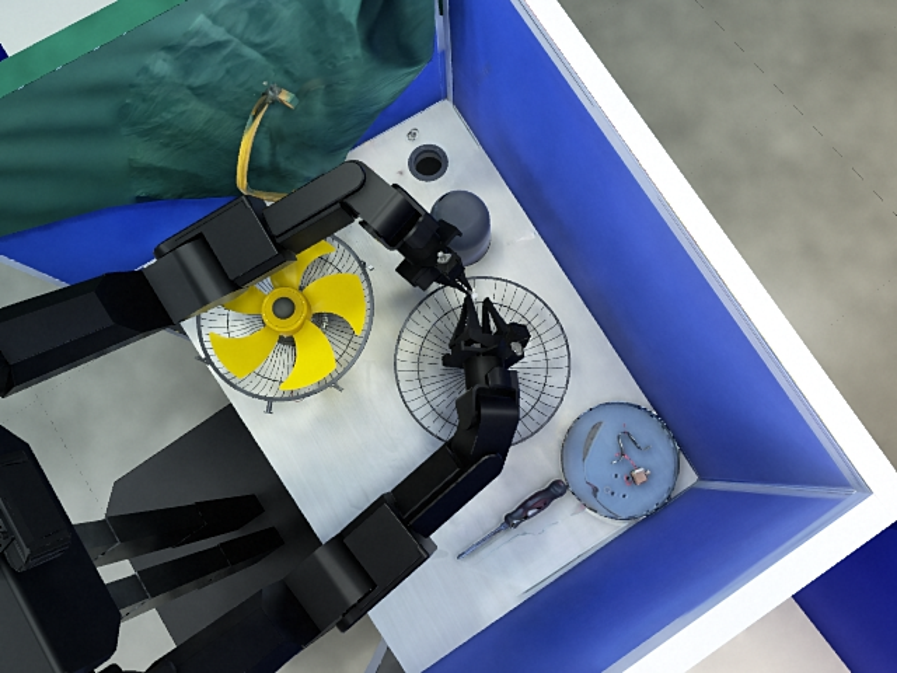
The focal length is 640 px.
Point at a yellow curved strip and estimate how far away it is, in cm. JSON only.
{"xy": [274, 90], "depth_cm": 91.0}
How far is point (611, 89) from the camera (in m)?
0.695
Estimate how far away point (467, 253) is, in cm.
110.8
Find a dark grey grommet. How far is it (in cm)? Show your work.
Position in the image: (437, 152)
Edge pixels: (408, 163), (448, 163)
Apparent size = 448 - 408 = 40 px
Real size ≈ 7.6 cm
Distance from the camera = focal length × real size / apparent size = 640 × 7.6 / 40 = 121.6 cm
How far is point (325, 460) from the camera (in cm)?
111.8
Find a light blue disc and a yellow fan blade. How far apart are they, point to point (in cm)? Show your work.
Light blue disc: pixel (585, 445), depth ≈ 110.2 cm
Yellow fan blade: pixel (330, 293), depth ≈ 104.8 cm
Difference in the image plane ≈ 50.0 cm
Depth difference = 110.2 - 104.8 = 5.4 cm
Total distance = √(difference in the image plane² + depth difference²) = √(50.0² + 5.4²) = 50.3 cm
